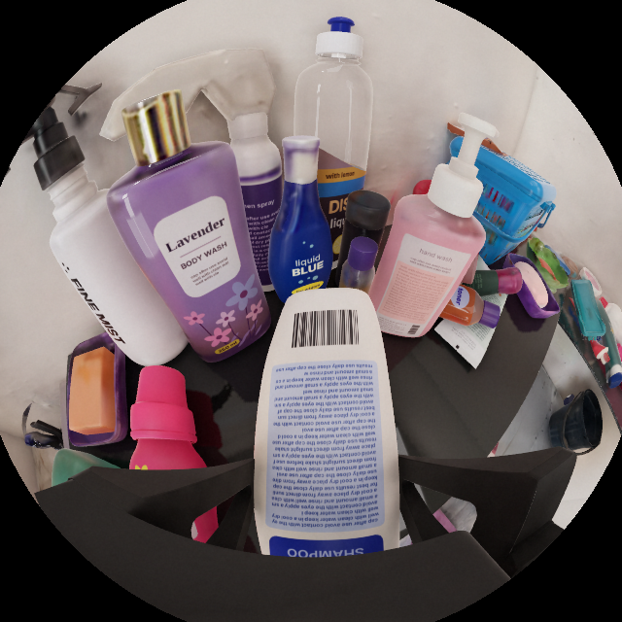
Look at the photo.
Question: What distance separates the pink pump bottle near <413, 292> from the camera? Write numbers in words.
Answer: Fifteen centimetres.

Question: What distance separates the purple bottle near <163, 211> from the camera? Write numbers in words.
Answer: Eight centimetres.

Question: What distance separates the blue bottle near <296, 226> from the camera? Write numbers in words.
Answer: Fifteen centimetres.

